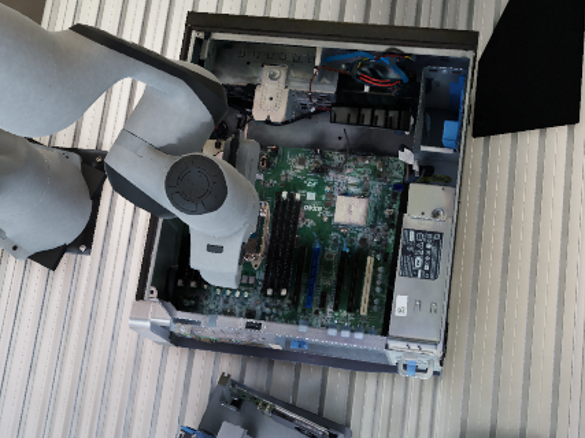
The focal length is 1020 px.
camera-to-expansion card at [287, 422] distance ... 140cm
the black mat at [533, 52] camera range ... 156cm
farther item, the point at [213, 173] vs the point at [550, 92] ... the point at [550, 92]
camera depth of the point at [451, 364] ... 145cm
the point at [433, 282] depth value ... 132cm
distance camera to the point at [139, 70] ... 111cm
